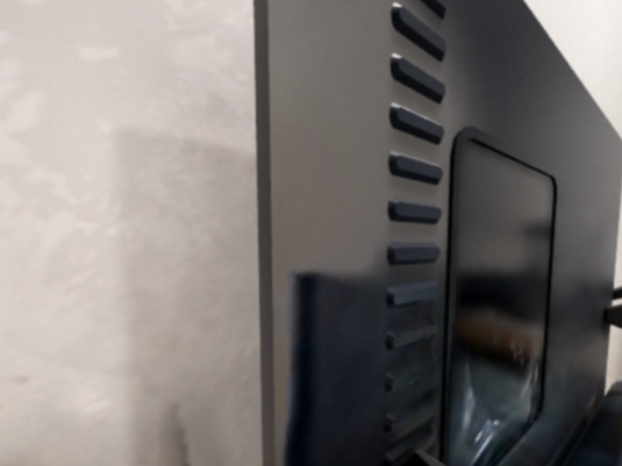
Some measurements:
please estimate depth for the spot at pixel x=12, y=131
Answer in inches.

3.8 inches from the camera.

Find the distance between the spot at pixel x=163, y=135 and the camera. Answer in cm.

Estimated at 12.4 centimeters.

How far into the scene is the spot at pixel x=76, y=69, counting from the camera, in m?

Roughly 0.109 meters from the viewpoint.

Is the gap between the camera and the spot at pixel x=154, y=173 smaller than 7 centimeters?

No.

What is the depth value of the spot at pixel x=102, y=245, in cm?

About 10.7 centimeters from the camera.

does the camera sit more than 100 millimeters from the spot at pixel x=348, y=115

No.

